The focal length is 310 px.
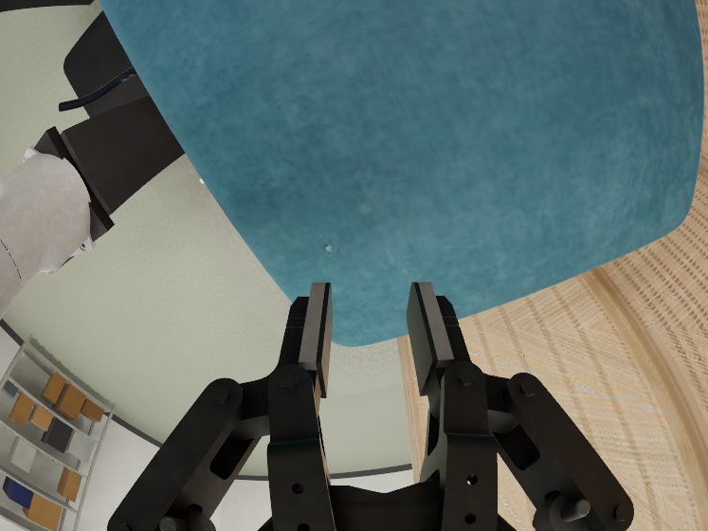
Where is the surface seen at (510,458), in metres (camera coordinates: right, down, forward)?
(0.048, 0.059, 0.074)

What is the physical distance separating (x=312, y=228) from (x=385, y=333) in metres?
0.209

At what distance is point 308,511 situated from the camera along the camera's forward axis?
0.047 meters

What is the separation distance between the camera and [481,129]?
0.275 m

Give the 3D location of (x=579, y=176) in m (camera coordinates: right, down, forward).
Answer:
(0.277, -0.109, 0.299)

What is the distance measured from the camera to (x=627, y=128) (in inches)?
9.86

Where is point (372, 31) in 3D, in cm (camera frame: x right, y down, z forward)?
(1.7, -20.7, 22.0)

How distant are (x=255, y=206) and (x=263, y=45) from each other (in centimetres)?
17.3

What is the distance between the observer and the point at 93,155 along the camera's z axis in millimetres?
298

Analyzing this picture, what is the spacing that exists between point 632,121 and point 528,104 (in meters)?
0.169

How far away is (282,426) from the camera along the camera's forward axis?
0.067 m

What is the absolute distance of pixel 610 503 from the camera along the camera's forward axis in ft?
0.135

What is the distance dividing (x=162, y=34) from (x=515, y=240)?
1.530 ft

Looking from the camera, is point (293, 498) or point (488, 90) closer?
point (293, 498)

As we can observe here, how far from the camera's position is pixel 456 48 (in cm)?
22.6

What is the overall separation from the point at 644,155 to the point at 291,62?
0.454 metres

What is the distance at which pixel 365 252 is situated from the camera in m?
0.371

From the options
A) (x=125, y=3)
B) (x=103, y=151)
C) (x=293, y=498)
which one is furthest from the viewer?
(x=103, y=151)

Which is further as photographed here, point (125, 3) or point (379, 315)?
point (379, 315)

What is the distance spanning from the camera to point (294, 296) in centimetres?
41.5

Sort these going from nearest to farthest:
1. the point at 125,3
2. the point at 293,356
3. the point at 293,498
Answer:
the point at 293,498
the point at 293,356
the point at 125,3

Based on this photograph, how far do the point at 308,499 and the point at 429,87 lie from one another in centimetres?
30.5
